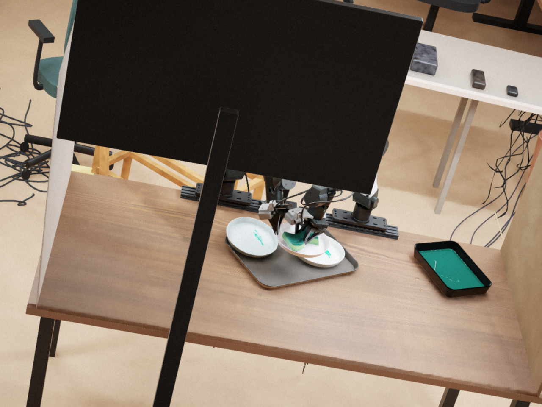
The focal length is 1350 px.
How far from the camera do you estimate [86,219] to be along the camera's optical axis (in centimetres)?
453.6

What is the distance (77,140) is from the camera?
11.995 feet

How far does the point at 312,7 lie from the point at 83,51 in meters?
0.606

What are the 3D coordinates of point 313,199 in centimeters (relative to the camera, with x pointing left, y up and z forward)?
(-13.6, 1.3, 433.3)

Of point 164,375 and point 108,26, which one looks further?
point 164,375

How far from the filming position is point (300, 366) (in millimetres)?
5363

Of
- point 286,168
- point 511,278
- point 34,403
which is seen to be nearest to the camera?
point 286,168

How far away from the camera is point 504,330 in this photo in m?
4.529

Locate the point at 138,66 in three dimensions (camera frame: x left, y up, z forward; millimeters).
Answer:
(348, 358, 3539)

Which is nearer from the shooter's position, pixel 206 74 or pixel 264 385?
pixel 206 74

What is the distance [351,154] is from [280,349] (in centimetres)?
78.2

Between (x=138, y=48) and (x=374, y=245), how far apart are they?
1567mm

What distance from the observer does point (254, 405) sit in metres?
5.107

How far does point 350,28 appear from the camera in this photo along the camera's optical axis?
11.447ft

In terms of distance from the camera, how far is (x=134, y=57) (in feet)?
11.561

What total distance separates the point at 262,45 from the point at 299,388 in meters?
2.075

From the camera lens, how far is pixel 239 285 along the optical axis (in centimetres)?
441.1
